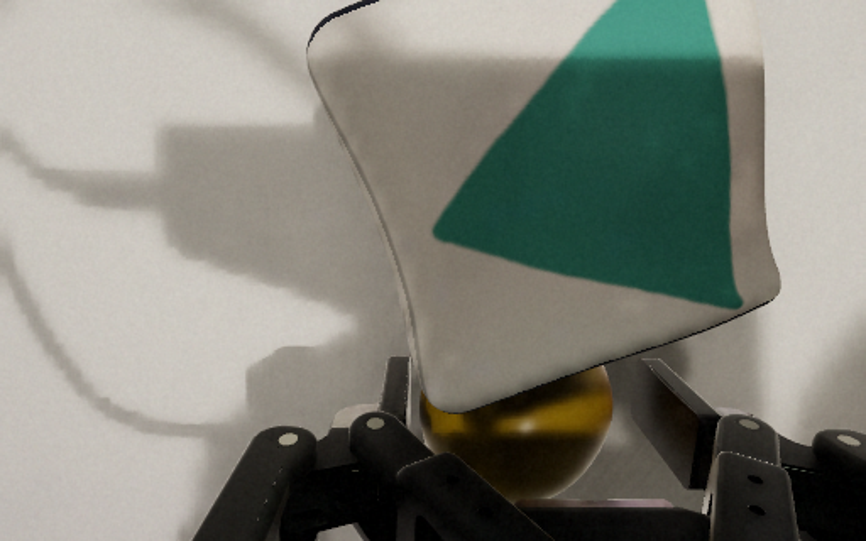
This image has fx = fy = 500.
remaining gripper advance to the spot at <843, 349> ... 1.7 centimetres
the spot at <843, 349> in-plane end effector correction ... right: 12.6 centimetres, then up: 0.0 centimetres
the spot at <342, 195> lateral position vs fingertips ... left: 5.9 centimetres
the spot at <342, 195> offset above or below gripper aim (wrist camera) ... up: 5.8 centimetres
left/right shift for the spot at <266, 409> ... left: 9.1 centimetres
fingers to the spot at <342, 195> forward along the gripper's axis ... 1.5 centimetres
